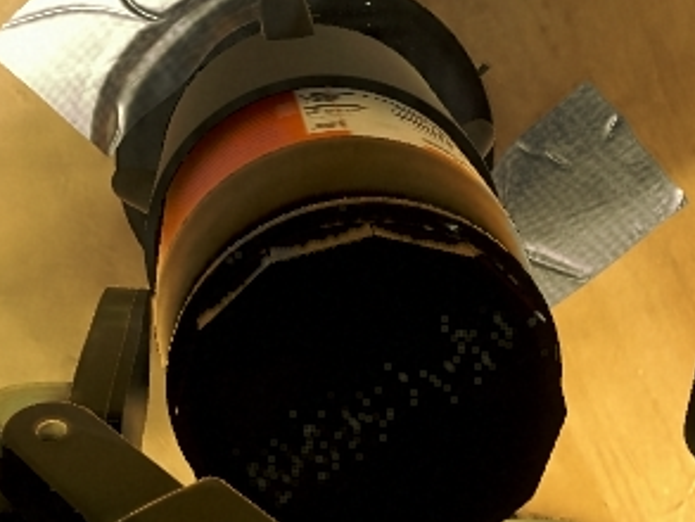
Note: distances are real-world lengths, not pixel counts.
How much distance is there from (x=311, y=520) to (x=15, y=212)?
0.148 metres

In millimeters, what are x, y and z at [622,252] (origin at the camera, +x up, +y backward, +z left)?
(3, -307, -78)

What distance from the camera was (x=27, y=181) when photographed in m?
0.277

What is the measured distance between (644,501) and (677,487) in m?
0.011

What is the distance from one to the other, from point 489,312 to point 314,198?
0.033m

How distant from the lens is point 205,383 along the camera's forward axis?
163mm

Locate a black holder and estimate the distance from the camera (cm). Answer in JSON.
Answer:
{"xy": [200, 22], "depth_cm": 26.0}

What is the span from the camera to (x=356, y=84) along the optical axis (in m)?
0.210

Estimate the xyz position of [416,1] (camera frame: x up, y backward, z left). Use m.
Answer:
(0.069, -0.269, -0.018)

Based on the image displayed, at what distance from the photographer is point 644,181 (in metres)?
0.299

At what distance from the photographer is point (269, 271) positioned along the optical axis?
0.493ft

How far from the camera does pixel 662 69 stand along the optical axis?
287 millimetres

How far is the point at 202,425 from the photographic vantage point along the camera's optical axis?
166 mm

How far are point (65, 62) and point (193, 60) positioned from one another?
0.121ft

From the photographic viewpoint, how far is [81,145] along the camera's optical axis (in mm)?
275
